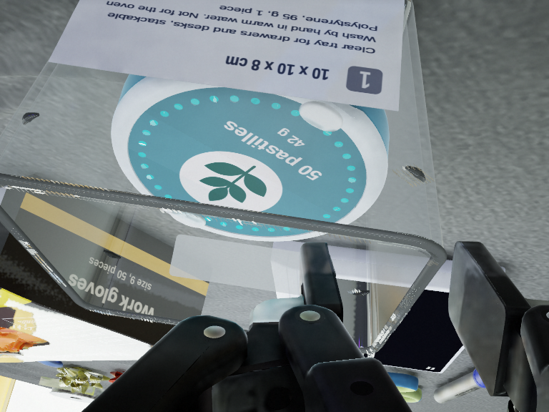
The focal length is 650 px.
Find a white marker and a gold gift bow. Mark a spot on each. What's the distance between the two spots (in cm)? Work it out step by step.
White marker: at (445, 395), depth ≈ 59.1 cm
Gold gift bow: at (68, 375), depth ≈ 84.8 cm
Difference across the image ≈ 42.9 cm
Depth difference = 84.8 - 59.1 = 25.7 cm
Distance = sqrt(difference across the image^2 + depth difference^2) = sqrt(42.9^2 + 25.7^2) = 50.0 cm
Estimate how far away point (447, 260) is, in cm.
33.1
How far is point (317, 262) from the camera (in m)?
0.154
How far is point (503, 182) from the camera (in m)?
0.254
